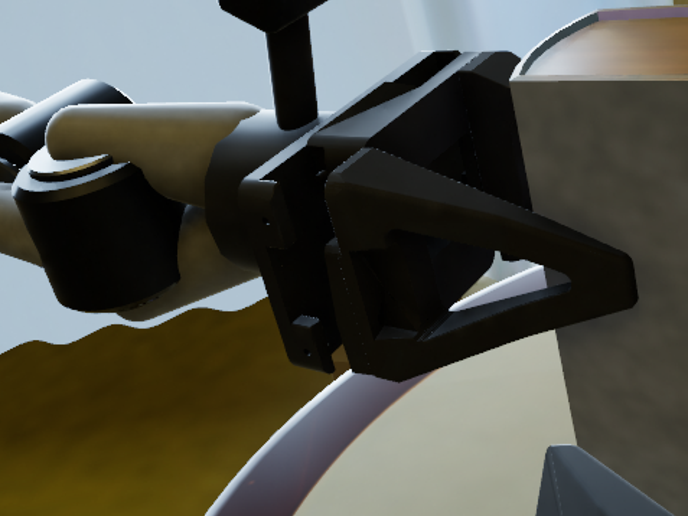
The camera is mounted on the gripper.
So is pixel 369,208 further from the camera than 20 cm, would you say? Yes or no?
Yes.
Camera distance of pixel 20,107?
45.6 cm.
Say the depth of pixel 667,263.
26.6 cm.
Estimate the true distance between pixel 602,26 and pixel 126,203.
16.6 cm.
